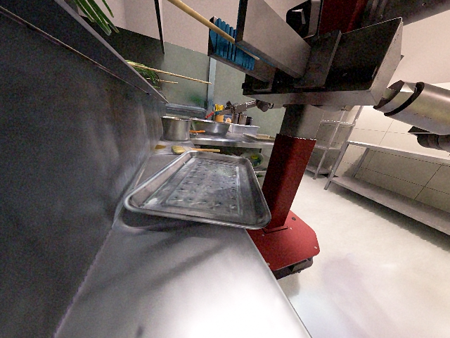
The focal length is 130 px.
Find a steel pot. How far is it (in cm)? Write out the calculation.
Position in the image: (178, 128)
Edges: (173, 141), (176, 117)
Size in the image = sqrt((176 - 173)^2 + (141 - 117)^2) = 24 px
True size ≈ 10.4 cm
Distance from the camera = focal length * true size / size in the image = 130 * 10.4 / 24 = 56.3 cm
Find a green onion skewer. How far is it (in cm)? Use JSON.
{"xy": [87, 8], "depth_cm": 11.3}
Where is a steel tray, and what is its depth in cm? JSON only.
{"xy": [190, 186], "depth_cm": 25.7}
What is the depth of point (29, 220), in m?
0.068
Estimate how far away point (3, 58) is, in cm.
6.0
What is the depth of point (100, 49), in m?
0.105
